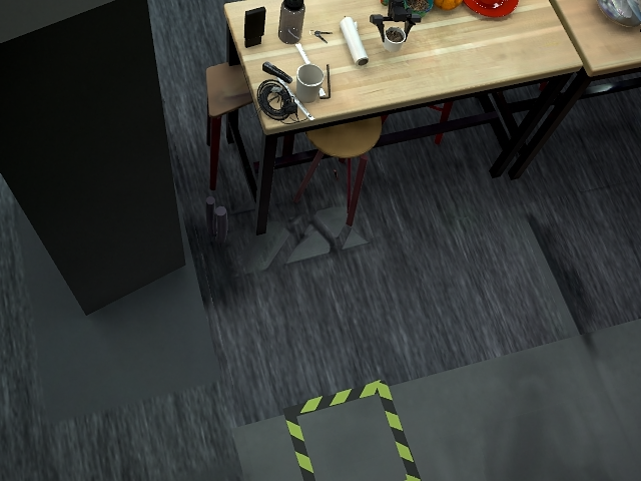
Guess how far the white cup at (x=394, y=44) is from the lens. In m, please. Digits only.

2.73

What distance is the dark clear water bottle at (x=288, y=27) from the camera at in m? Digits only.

2.70

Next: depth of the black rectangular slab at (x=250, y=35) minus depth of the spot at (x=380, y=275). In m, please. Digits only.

-0.81

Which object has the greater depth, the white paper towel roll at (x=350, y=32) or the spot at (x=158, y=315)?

spot at (x=158, y=315)

